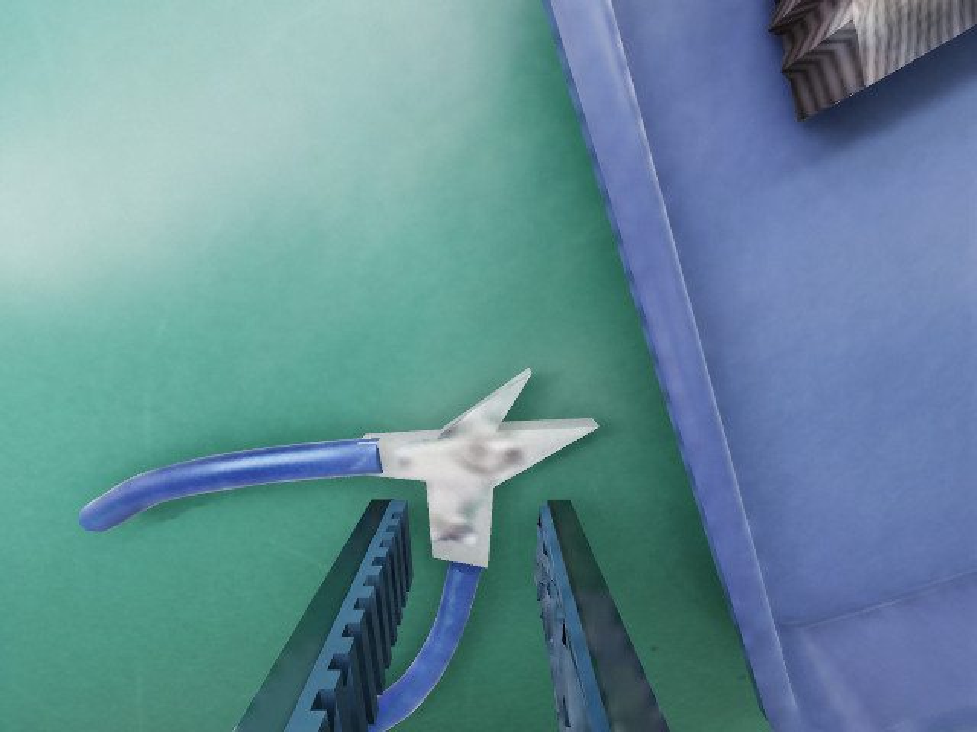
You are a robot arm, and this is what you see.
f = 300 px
> Which of the spot at (823, 470) and the spot at (957, 539) is closer to the fingertips of the robot arm?
Between the spot at (957, 539) and the spot at (823, 470), the end-of-arm tool is nearest to the spot at (823, 470).
> Which side would I find the spot at (886, 354) on relative to my fingers, left or right?
Aligning the TCP with the spot at (886, 354) requires a shift to the right.
> In the eye-in-hand camera, how far vertically is the spot at (886, 354) from the gripper's approach line?
The vertical component of the spot at (886, 354)'s offset from the gripper axis, in the wrist image, is 5 centimetres up.
